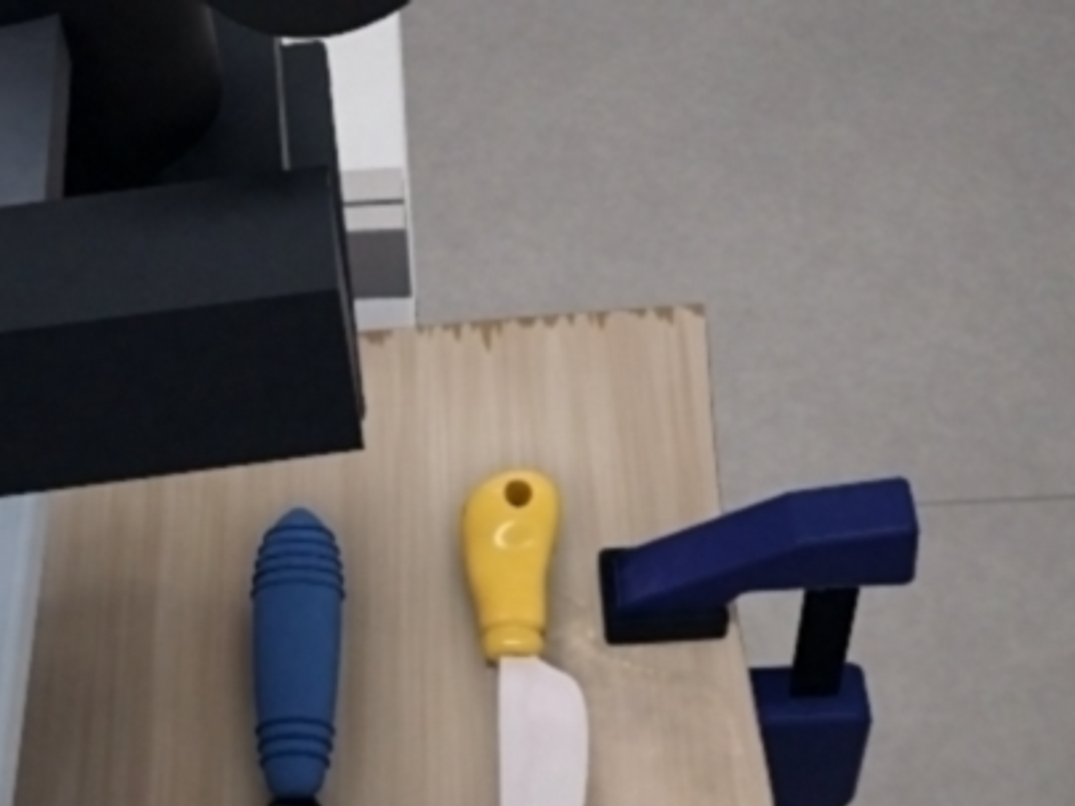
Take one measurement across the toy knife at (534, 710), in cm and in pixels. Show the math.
Real span ≈ 2.2 cm
Edges: (497, 714), (585, 705)
Span in pixels = √((585 − 497)² + (714 − 705)²) = 88 px
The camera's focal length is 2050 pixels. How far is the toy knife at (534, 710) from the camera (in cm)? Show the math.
Depth = focal length × real span / span in pixels = 2050 × 2.2 / 88 = 51.2 cm
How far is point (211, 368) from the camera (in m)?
0.240
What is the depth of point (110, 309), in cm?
23.4
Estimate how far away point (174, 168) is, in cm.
31.0
